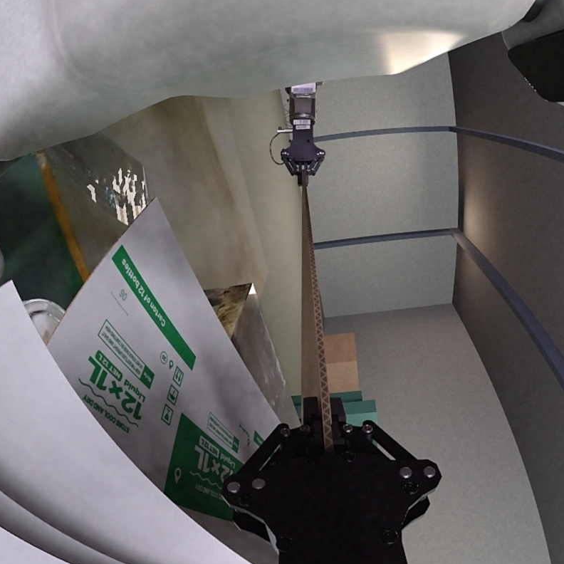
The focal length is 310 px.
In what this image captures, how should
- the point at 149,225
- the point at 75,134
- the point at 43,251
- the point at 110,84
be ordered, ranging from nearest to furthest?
the point at 110,84 < the point at 75,134 < the point at 149,225 < the point at 43,251

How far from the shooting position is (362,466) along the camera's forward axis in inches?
4.21

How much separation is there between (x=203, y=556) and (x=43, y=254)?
1240 mm

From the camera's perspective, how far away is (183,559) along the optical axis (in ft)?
0.50

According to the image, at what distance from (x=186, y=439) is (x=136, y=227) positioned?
391 mm

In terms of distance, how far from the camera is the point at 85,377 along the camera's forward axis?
31.7cm

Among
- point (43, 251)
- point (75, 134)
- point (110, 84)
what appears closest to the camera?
point (110, 84)

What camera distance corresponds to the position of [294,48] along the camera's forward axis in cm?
11.1

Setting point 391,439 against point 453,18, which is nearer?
point 453,18

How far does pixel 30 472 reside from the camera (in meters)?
0.08

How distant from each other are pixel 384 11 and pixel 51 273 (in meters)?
1.34

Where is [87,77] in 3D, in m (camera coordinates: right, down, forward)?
(-0.092, -0.097, 0.101)

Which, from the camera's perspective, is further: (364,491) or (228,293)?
(228,293)

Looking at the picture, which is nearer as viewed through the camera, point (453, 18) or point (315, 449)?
point (453, 18)

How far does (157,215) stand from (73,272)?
0.91 meters

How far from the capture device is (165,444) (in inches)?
17.37

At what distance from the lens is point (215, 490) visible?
549 millimetres

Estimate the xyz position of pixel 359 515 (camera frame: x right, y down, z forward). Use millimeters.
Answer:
(27, 83, 84)

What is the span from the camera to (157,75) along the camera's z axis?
10.6 centimetres

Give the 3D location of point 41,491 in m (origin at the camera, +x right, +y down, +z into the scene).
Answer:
(-0.109, 0.088, 0.082)

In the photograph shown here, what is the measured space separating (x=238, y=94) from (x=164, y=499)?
0.32 meters

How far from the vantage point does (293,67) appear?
0.16 meters

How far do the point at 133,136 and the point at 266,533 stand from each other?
6.631 ft
